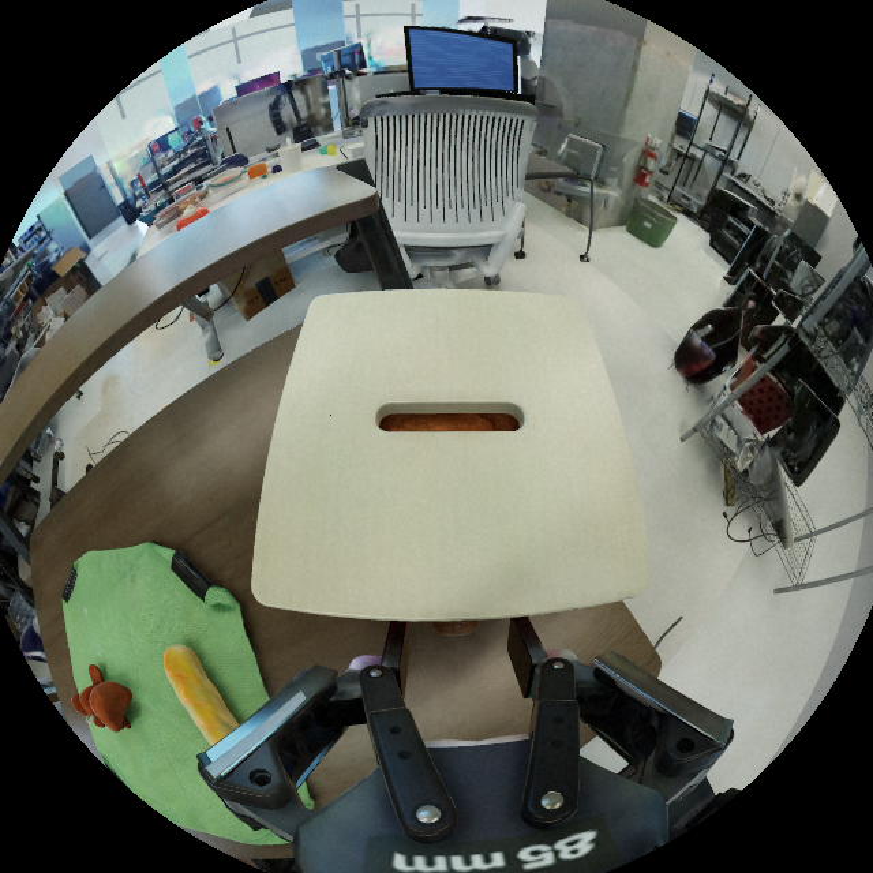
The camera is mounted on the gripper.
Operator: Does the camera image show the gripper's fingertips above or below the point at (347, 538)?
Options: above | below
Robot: below
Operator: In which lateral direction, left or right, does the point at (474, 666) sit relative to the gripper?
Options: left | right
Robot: right
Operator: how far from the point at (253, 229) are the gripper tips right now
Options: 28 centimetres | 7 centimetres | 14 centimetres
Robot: 28 centimetres
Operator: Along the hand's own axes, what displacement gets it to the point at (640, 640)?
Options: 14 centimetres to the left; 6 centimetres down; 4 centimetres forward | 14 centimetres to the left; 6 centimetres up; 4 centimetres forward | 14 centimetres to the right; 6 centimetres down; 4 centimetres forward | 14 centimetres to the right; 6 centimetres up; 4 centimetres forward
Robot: 14 centimetres to the right; 6 centimetres down; 4 centimetres forward
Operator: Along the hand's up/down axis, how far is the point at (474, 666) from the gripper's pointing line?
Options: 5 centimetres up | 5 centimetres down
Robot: 5 centimetres down
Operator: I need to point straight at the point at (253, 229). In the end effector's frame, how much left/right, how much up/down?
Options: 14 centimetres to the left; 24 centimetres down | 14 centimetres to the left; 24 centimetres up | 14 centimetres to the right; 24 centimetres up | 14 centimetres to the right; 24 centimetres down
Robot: 14 centimetres to the left; 24 centimetres up
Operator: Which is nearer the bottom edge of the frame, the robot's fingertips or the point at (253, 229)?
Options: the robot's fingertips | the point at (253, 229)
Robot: the robot's fingertips
